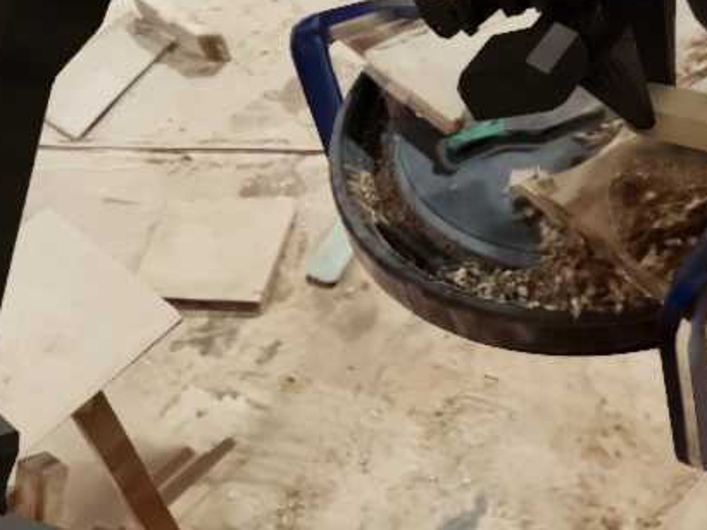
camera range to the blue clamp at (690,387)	73.1 centimetres.
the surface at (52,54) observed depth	54.9 centimetres.
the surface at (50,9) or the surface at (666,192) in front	The surface at (50,9).
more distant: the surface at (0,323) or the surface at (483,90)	The surface at (0,323).
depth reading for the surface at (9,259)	58.7 centimetres.
